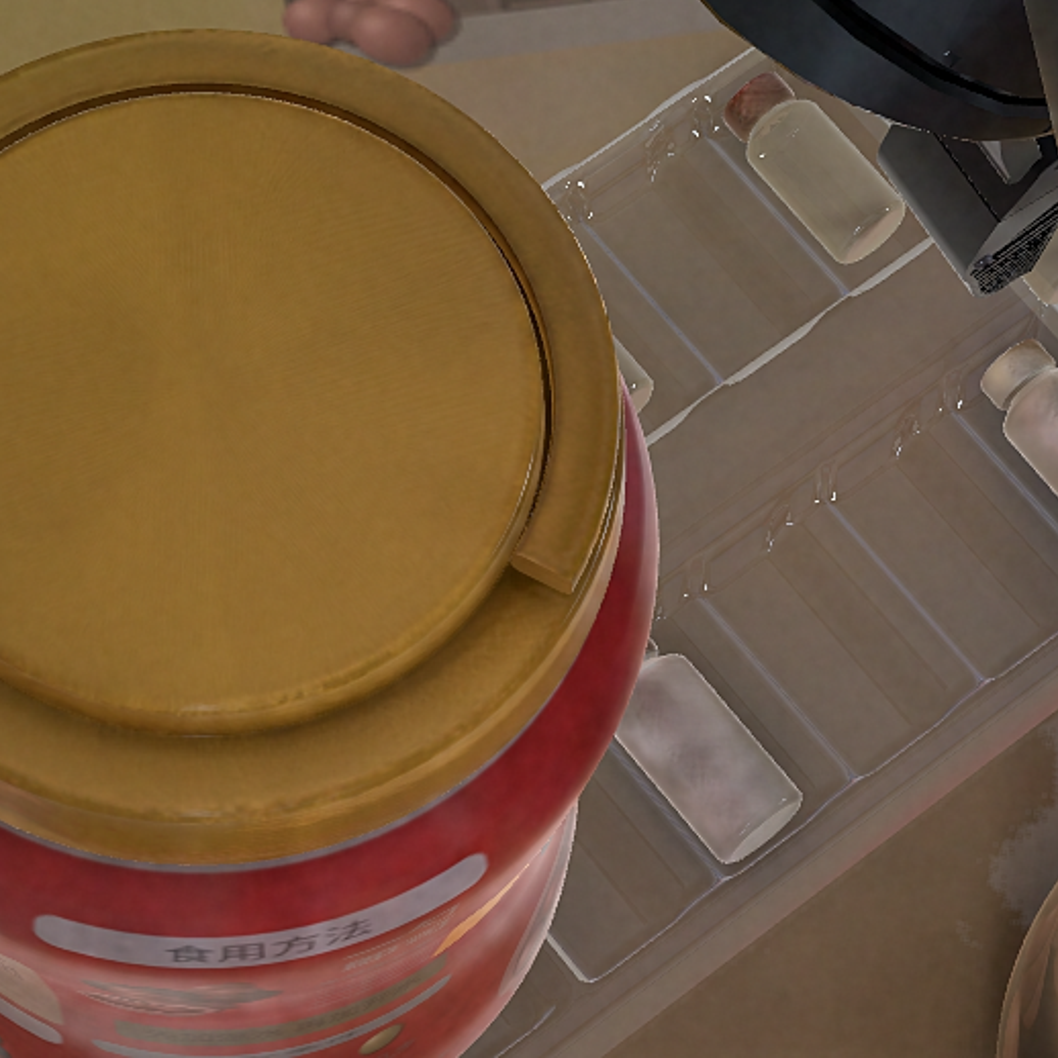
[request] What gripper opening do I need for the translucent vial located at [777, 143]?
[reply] 0.019 metres
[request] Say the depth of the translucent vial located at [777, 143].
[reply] 0.824 metres
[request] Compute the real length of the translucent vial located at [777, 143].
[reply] 0.044 metres
